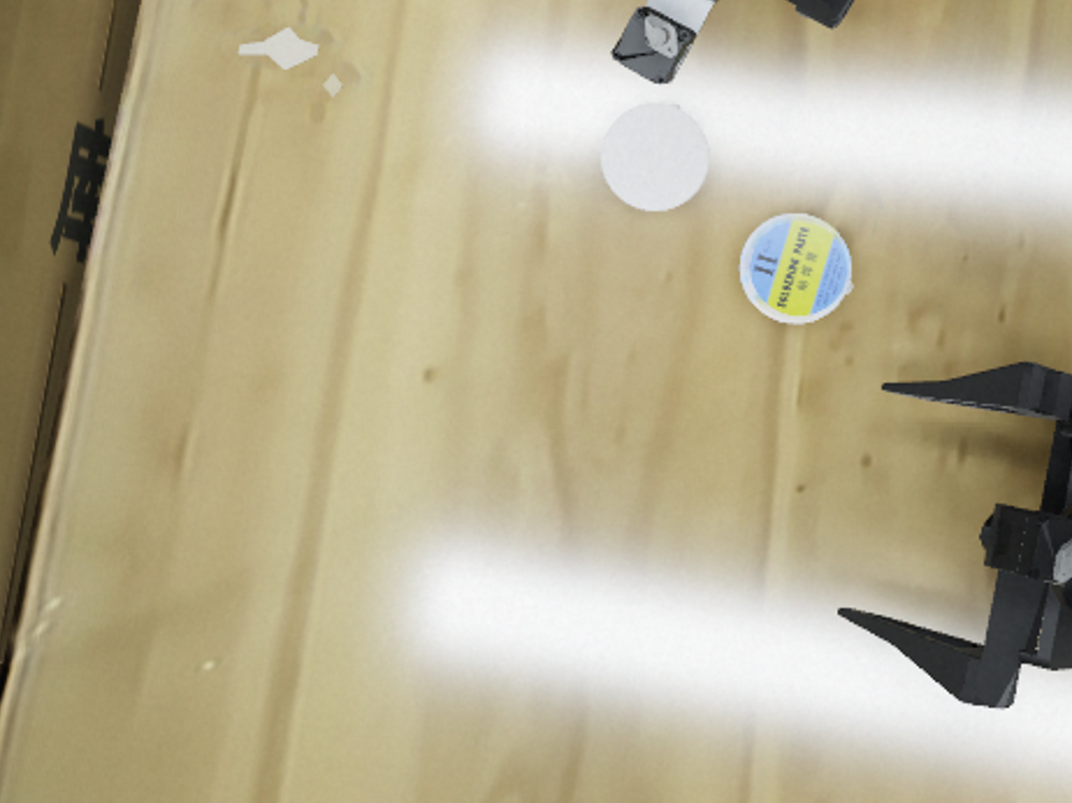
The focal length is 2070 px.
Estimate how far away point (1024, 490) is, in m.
1.002
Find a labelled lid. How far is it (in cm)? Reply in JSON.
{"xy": [808, 265], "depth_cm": 102.8}
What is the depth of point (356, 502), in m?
1.065
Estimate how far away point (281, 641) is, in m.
1.064
